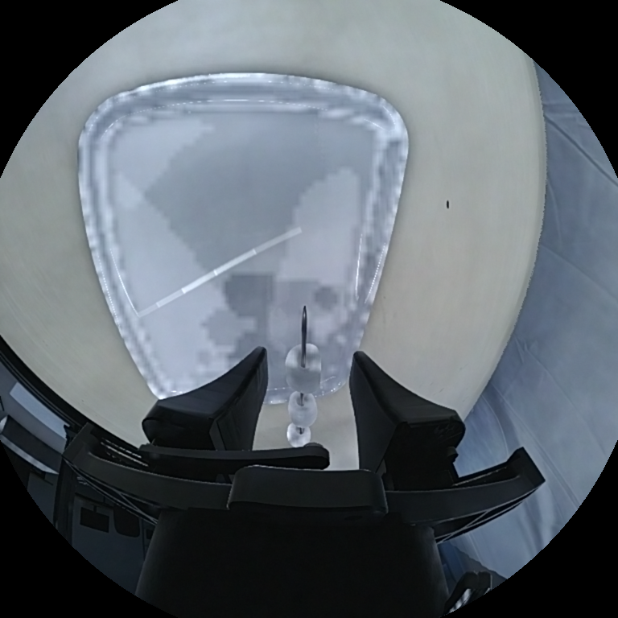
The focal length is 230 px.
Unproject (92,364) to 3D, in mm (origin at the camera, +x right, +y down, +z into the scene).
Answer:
(-217, 56, 154)

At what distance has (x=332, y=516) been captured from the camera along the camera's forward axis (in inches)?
0.81

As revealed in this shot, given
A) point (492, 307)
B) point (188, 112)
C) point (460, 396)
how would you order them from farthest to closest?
1. point (460, 396)
2. point (492, 307)
3. point (188, 112)

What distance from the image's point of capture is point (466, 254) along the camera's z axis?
180 mm

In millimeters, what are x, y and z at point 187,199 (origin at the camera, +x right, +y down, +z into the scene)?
(-66, -59, 103)

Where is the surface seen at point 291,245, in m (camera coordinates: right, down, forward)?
(-0.010, -0.038, 0.136)

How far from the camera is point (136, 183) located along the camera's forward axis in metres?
0.089

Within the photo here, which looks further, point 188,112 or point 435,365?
point 435,365

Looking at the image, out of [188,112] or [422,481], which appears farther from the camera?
[188,112]

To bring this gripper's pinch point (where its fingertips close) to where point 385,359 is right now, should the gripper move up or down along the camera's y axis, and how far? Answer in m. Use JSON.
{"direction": "down", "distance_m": 0.026}

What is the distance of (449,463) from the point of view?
0.052 meters

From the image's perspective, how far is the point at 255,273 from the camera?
0.459 feet

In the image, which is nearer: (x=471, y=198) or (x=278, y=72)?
(x=278, y=72)

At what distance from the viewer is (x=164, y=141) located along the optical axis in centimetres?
8.1

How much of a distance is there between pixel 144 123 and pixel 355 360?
0.548 feet

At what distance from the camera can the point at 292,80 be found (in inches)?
2.87

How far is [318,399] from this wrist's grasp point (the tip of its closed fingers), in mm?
157

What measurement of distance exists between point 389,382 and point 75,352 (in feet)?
0.877

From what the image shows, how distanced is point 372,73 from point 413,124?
0.043m

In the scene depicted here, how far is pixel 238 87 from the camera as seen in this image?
0.072m

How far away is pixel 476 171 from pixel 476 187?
0.047 feet

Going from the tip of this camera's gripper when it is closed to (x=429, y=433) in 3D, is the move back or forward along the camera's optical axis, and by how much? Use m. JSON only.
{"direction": "back", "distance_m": 0.070}

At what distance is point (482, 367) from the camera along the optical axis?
0.358 m

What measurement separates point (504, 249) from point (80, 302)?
0.412 metres

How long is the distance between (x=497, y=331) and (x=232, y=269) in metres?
0.395

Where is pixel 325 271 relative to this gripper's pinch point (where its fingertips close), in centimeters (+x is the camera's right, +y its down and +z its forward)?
(1.1, -5.4, 3.4)

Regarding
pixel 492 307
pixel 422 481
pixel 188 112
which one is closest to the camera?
pixel 422 481
